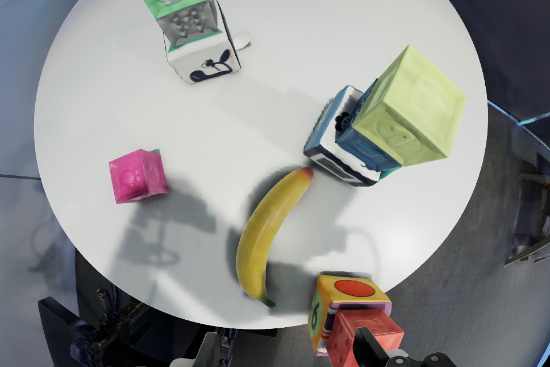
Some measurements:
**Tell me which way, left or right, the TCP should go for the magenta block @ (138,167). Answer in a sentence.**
For alignment with the magenta block @ (138,167), the direction of travel is left.

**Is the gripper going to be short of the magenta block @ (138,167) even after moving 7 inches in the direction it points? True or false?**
false

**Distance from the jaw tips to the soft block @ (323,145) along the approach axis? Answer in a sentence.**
Depth-wise, along the approach, the soft block @ (323,145) lies in front of the fingers by 8 centimetres.

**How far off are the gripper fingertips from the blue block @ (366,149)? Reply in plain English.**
Straight-line range from the fingertips to the blue block @ (366,149): 16 centimetres.

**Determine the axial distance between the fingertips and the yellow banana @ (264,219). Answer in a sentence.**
Projected onto the approach axis, the distance from the fingertips to the yellow banana @ (264,219) comes to 12 centimetres.

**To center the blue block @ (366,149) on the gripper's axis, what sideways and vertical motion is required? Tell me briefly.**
It's 7 centimetres right and 13 centimetres up.

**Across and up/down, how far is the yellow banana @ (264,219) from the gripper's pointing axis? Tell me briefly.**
You'd move 2 centimetres left and 6 centimetres up.

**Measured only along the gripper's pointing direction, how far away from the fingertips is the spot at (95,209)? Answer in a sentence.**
Counting only the direction the gripper points, the spot at (95,209) is ahead of the jaw tips by 16 centimetres.

